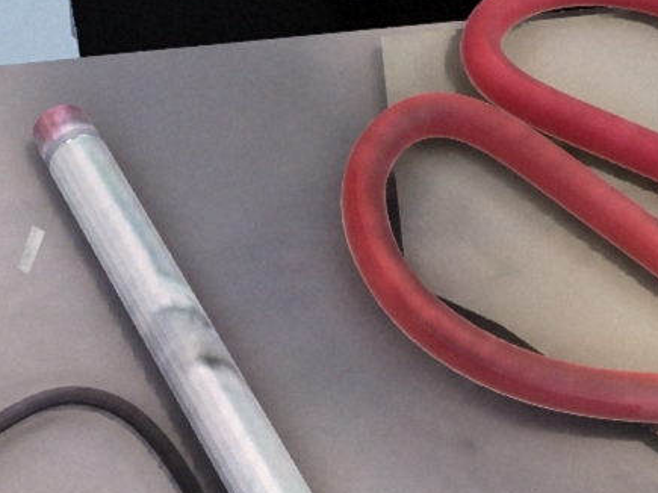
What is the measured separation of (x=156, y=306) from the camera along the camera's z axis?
23.6 cm

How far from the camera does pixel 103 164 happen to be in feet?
0.828

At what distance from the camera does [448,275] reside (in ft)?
0.837

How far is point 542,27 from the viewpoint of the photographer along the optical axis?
0.295 metres

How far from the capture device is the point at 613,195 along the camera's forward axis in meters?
0.256

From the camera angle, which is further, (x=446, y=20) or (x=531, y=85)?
(x=446, y=20)

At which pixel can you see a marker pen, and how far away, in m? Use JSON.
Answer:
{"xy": [223, 393], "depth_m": 0.227}

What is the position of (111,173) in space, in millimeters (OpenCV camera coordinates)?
(-41, -14, 252)

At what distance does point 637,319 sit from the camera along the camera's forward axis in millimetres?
254

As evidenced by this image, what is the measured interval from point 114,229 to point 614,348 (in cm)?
9.4

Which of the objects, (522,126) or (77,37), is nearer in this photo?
(522,126)

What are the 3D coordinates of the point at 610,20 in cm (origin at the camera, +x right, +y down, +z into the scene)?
(6.1, -4.9, 29.8)

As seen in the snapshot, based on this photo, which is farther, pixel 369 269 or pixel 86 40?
pixel 86 40

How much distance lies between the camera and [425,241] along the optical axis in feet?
0.851

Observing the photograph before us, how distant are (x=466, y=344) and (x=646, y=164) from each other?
6.0 centimetres

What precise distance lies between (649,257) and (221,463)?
0.293 ft

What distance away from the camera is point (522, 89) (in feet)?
0.886

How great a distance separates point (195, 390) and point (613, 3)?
13.2 cm
